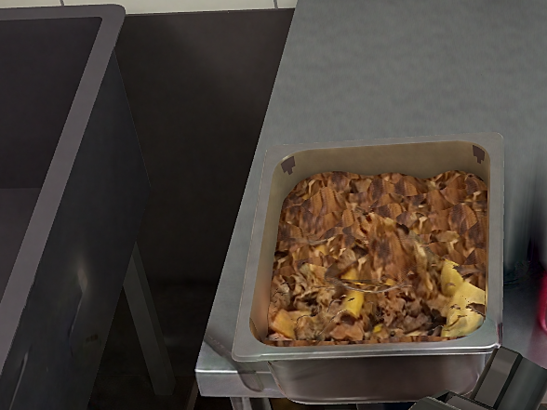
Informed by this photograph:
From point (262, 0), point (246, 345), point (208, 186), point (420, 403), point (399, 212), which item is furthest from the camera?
point (208, 186)

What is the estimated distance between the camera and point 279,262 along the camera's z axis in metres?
1.830

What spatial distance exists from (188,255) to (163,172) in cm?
16.6

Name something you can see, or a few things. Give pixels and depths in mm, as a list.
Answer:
- steel food pan [415, 159]: 1901 mm

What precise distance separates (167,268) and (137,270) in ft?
0.448

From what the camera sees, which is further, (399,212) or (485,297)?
(399,212)

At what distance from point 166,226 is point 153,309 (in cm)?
12.8

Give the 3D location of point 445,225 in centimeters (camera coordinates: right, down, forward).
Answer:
(17.7, 2.1, 183.5)

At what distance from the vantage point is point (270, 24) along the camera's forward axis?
94.50 inches

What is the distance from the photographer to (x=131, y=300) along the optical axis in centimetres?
265.4

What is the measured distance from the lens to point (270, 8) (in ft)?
7.838

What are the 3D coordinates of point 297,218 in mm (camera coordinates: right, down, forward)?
(25, 14, 1885)

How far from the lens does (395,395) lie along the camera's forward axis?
1731 millimetres

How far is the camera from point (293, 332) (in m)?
1.760

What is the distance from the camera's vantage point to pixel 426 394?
1725 mm

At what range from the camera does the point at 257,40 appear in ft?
7.946

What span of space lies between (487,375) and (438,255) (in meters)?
0.297

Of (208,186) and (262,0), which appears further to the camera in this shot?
(208,186)
